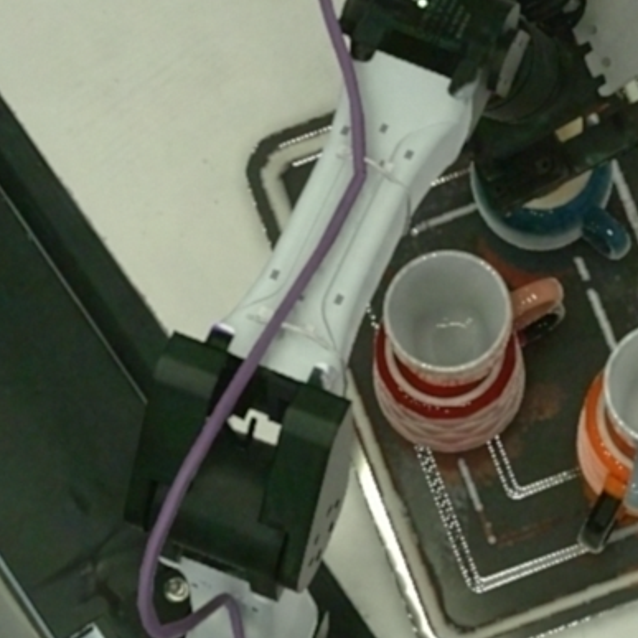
1. What distance separates the surface at (305, 225) from the camera? Answer in a sentence.
The range from the camera to the surface at (305, 225) is 1.42 m.
2. Would you say the surface at (393, 23) or the surface at (406, 338) is farther from the camera? Answer in a sentence.
Comparing the surface at (393, 23) with the surface at (406, 338), the object at greater depth is the surface at (406, 338).
3. Tell me how far it is between the surface at (305, 225) and the pink mug at pixel (475, 314). Answer in a sentence.
The 3D distance between the surface at (305, 225) and the pink mug at pixel (475, 314) comes to 0.34 m.
4. Tell me the distance between the surface at (106, 160) and the surface at (353, 452). Answer in a sentence.
The surface at (106, 160) and the surface at (353, 452) are 0.25 m apart.
5. How far into the scene is the pink mug at pixel (475, 314), counting from the camera? Answer in a sentence.
The z-distance from the camera to the pink mug at pixel (475, 314) is 1.74 m.
6. Report the depth value at the surface at (101, 335). Answer in a sentence.
From where the picture was taken, the surface at (101, 335) is about 1.88 m away.
7. Depth of the surface at (106, 160) from the viewer? Answer in a sentence.
Seen from the camera, the surface at (106, 160) lies at a depth of 1.89 m.
